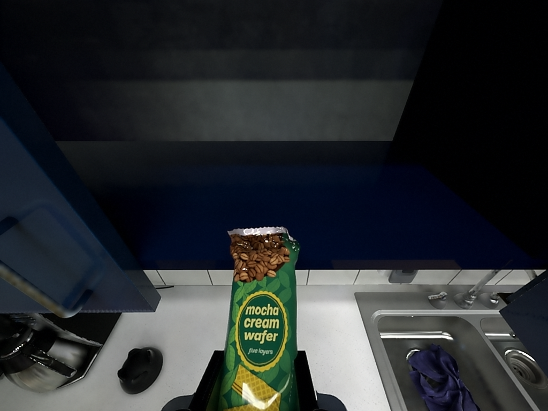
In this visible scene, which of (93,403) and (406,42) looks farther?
(93,403)

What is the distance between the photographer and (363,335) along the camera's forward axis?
2.428ft

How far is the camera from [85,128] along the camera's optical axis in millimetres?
456

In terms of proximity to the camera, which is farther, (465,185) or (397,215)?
(465,185)

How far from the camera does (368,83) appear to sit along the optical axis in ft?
1.327

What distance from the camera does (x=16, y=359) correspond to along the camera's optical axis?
53.5 cm

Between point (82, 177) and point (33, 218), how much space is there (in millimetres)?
251

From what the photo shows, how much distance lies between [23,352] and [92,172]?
56.6 cm

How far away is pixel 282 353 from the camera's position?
0.346 ft

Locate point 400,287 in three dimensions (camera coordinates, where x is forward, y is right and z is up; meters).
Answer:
(0.884, 0.537, -0.350)

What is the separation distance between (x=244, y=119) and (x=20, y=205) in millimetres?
371

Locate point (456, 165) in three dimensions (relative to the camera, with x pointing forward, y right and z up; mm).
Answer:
(309, 273, 60)

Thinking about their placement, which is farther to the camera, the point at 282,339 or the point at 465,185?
the point at 465,185

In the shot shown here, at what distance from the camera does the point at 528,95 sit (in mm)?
222

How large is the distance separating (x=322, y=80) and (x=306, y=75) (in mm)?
32

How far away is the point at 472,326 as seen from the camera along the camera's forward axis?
77.1 cm

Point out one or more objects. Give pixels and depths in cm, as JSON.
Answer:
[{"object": "purple cloth", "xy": [458, 397], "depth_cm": 65.8}, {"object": "faucet spout", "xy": [493, 272], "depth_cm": 69.9}, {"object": "green snack bar", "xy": [264, 289], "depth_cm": 12.3}]

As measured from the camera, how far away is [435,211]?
280mm
